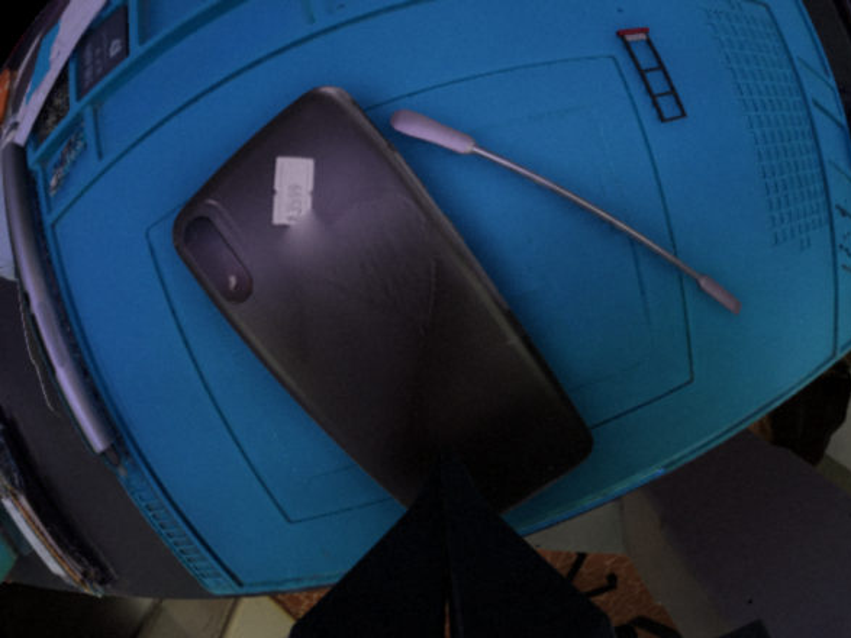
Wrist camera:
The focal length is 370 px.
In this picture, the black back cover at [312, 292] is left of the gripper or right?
The answer is left.
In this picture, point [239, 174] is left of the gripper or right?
The answer is left.
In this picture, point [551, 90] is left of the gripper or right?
The answer is right.
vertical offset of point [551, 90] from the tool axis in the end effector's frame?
Move 11.4 cm up.
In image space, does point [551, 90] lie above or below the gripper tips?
Point [551, 90] appears above the gripper tips in the image.
